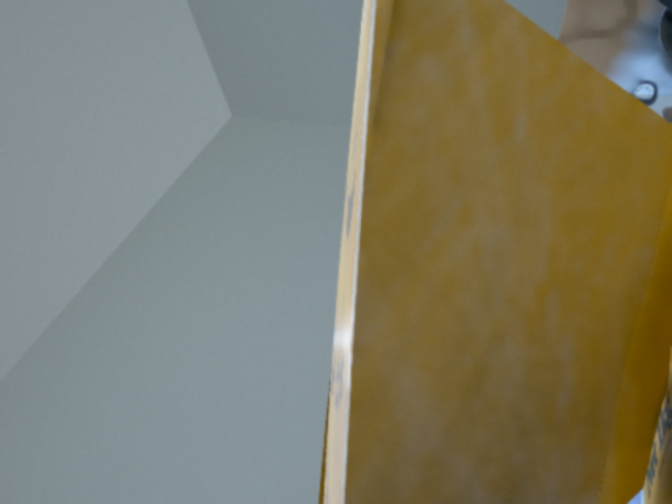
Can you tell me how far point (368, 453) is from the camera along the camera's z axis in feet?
0.830

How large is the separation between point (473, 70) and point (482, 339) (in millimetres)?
157

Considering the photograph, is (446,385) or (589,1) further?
(589,1)

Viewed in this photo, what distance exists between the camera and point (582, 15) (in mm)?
1595

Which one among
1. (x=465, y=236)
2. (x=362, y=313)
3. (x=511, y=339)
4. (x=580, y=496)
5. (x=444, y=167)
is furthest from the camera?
(x=580, y=496)

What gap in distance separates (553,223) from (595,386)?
0.623ft

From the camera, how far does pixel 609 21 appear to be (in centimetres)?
155.4

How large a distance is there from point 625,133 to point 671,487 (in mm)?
422

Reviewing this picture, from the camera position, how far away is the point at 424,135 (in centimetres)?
25.3

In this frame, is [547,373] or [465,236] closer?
[465,236]

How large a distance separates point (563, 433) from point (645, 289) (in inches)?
6.47

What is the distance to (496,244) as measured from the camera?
0.310 m

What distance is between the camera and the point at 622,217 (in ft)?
1.384

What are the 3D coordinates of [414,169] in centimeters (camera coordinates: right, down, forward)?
(3.8, -4.0, 25.2)

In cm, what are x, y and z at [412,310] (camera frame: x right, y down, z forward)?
(3.9, 3.0, 26.7)

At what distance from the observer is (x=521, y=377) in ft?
1.190

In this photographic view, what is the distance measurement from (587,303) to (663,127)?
6.68 inches

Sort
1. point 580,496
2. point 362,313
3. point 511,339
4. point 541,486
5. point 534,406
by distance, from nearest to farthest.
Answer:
1. point 362,313
2. point 511,339
3. point 534,406
4. point 541,486
5. point 580,496

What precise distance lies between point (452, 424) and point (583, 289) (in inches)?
6.71

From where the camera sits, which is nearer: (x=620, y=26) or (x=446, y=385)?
(x=446, y=385)

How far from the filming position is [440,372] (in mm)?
292

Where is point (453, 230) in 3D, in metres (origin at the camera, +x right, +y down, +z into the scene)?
(0.063, -0.012, 0.280)

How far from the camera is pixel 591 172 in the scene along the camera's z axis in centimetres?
37.4
